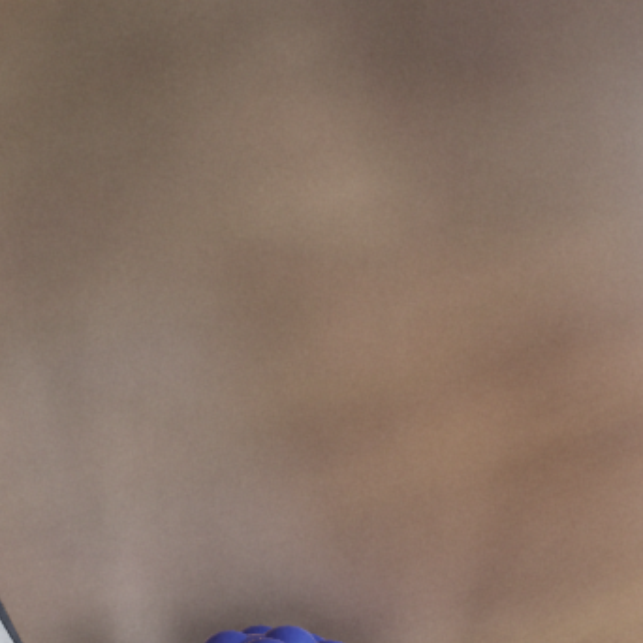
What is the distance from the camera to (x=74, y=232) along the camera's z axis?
12.7cm

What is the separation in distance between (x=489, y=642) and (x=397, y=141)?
0.107 meters

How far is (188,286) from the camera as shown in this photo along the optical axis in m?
0.130

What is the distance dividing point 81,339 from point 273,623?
0.231 ft

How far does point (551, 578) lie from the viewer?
0.145 metres

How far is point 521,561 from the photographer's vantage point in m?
0.144

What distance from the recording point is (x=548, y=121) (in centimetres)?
12.9

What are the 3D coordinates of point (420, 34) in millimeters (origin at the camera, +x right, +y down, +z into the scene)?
(18, -52, 125)

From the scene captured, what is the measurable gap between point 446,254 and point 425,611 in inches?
2.93

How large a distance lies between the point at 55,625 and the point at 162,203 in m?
0.092

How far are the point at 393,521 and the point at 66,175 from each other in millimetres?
91

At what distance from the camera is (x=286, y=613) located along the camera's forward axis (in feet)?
0.467

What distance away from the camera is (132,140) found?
0.125 m

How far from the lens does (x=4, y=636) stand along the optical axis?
3.078 ft

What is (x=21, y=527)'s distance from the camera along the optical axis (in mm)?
136

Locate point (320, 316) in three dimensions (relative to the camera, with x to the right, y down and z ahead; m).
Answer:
(0.000, -0.001, 0.132)

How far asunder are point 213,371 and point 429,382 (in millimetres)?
40

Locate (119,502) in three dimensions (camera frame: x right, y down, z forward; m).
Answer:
(-0.040, 0.036, 0.136)
